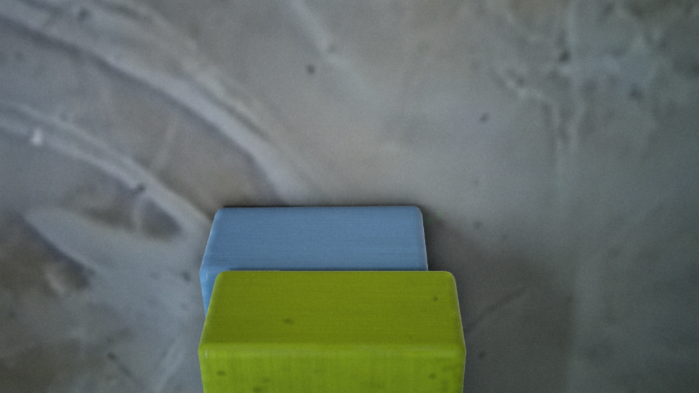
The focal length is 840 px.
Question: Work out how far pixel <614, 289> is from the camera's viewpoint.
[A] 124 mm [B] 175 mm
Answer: A

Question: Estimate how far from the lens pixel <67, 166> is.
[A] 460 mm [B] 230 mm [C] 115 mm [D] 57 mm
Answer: C

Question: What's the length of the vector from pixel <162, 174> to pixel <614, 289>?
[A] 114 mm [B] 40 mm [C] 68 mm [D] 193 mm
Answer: C

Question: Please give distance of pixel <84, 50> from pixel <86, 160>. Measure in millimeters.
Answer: 16 mm

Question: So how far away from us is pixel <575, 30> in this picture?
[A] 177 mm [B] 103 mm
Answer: B

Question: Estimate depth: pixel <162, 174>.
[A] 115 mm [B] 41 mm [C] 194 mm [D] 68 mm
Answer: A

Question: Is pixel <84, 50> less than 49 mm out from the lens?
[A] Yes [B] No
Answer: B

